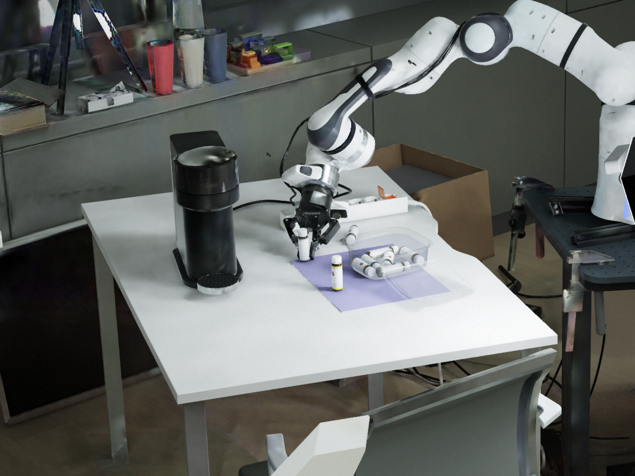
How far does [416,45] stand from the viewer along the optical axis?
13.140ft

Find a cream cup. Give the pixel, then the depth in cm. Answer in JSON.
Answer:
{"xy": [190, 58], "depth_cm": 521.0}

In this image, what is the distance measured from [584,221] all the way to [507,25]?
1.689 feet

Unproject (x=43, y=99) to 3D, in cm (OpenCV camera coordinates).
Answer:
(-77.7, -39.3, 496.4)

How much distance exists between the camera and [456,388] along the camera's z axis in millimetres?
3135

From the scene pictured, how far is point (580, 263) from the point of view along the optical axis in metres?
3.846

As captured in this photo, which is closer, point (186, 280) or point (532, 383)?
point (532, 383)

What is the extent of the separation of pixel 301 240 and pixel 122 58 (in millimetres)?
1384

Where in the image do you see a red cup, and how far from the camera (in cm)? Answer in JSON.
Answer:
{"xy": [158, 73], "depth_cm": 516.0}

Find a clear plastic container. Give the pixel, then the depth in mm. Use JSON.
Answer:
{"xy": [419, 278], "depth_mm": 3830}

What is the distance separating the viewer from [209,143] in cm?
393.1

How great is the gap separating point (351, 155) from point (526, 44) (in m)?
0.474

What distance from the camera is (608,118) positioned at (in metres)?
3.979

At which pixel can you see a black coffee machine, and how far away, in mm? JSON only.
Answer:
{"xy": [201, 249], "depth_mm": 3872}

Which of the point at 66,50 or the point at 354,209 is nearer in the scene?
the point at 354,209

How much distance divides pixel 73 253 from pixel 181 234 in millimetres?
1167

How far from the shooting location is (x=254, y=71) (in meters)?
5.367

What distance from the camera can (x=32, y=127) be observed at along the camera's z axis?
4910mm

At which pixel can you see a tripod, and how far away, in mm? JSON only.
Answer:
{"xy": [66, 19], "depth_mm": 5020}

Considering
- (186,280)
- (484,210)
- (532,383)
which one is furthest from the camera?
(484,210)

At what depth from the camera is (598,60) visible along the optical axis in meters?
3.884

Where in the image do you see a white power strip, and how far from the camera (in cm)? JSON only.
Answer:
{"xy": [389, 208], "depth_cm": 429.8}

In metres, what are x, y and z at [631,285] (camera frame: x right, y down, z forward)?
(0.684, 0.104, 3.811)
